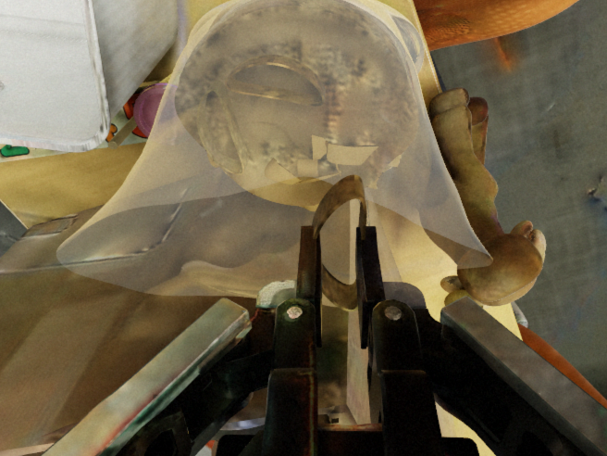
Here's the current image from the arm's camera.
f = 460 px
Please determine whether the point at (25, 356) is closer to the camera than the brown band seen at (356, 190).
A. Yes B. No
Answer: B.
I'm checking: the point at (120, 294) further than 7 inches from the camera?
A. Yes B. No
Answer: A.
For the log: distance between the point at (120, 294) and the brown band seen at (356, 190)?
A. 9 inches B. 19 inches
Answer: A.
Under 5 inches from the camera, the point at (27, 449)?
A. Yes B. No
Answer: B.
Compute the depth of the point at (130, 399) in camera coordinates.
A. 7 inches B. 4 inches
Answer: B.
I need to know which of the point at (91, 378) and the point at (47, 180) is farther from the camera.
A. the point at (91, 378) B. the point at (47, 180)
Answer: B.
